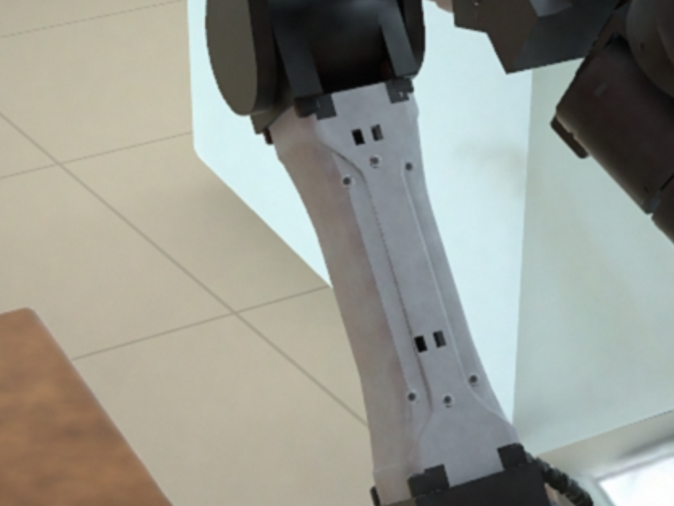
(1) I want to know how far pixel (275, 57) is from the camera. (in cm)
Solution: 88.0
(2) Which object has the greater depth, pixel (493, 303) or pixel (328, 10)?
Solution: pixel (493, 303)
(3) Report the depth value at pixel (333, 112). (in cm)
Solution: 87.9
